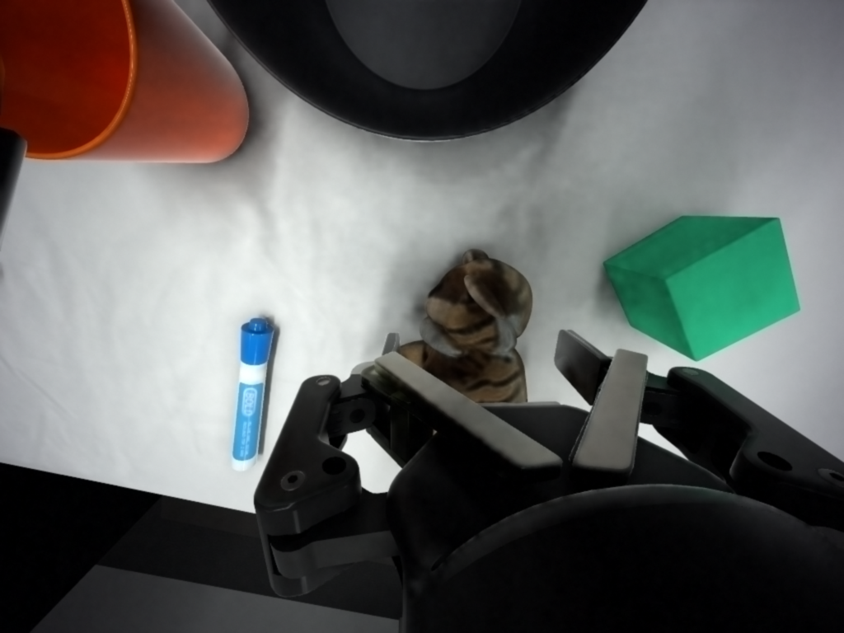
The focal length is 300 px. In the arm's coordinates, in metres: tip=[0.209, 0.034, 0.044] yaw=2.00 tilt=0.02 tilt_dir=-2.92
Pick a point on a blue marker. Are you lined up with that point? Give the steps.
Blue marker: at (245, 418)
Spot straight below the gripper: (471, 329)
Error right in the picture: about -0.156 m
Error up in the picture: about -0.065 m
Picture right, in the arm's axes = (cos(yaw), sin(yaw)) = (cos(2.00), sin(2.00)) = (-0.416, 0.909)
Picture up, in the arm's axes = (-sin(yaw), cos(yaw)) = (-0.909, -0.416)
Move = error right * picture right + error up * picture up = -0.156 * (-0.416, 0.909) + (-0.065) * (-0.909, -0.416) = (0.124, -0.115) m
New position = tip + move = (0.209, 0.034) + (0.124, -0.115) = (0.333, -0.081) m
Length of the move = sqrt(0.124^2 + (-0.115)^2) = 0.169 m
Lined up (within 0.02 m)? 0.169 >= 0.02, so no
